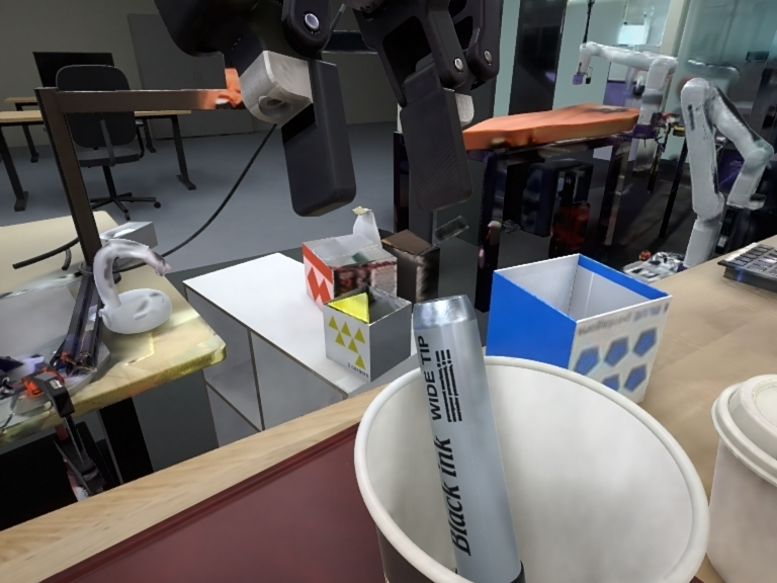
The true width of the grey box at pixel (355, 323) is 16 centimetres.
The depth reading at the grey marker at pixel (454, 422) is 14 centimetres.
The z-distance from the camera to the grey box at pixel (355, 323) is 80 centimetres.
